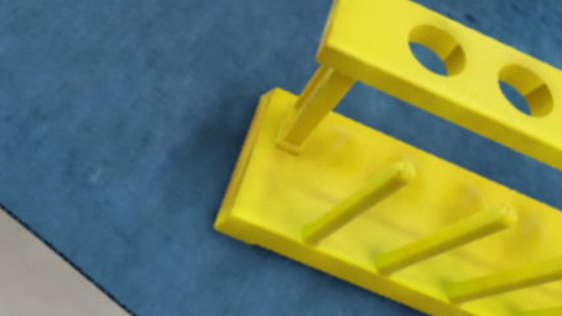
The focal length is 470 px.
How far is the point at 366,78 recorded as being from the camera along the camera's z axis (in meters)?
0.145

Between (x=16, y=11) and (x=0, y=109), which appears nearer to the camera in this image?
(x=0, y=109)

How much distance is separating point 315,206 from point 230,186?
36 millimetres

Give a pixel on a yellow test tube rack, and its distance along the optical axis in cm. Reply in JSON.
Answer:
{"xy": [510, 281], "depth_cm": 17.1}

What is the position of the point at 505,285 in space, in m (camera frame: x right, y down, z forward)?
(0.078, 0.044, 0.174)

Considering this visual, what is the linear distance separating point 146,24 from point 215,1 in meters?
0.041

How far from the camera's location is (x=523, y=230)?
231 millimetres

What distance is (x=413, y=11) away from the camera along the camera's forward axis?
0.155 metres

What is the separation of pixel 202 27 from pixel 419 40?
11.6cm

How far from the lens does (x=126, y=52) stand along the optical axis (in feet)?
0.704

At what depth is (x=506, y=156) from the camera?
10.51 inches

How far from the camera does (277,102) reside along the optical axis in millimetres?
212

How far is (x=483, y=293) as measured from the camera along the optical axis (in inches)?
7.24

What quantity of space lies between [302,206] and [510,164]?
0.136 m

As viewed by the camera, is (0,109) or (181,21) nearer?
(0,109)

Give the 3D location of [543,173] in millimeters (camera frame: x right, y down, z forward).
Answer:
(142, 8, 270)

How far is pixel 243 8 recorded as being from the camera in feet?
0.820

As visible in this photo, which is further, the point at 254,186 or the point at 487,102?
the point at 254,186
